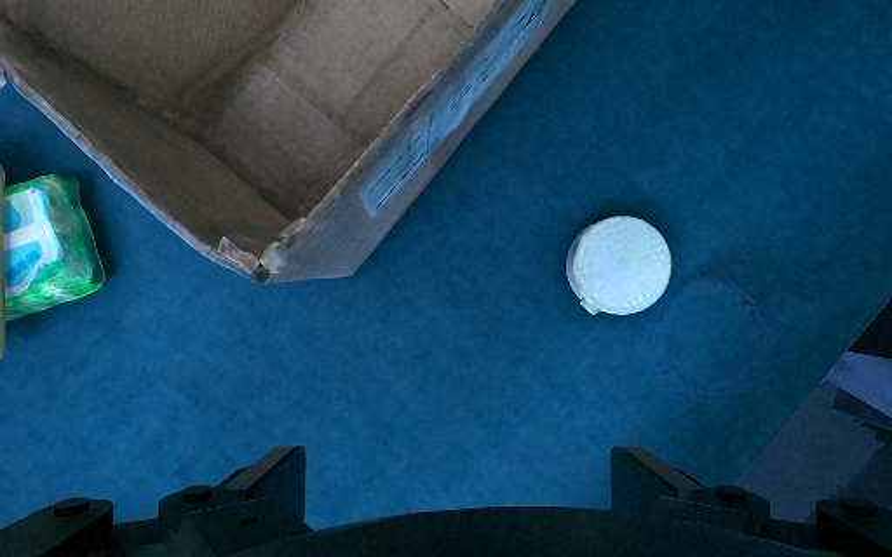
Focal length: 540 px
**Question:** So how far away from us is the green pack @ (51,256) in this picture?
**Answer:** 296 mm

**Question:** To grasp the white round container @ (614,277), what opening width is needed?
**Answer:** 57 mm

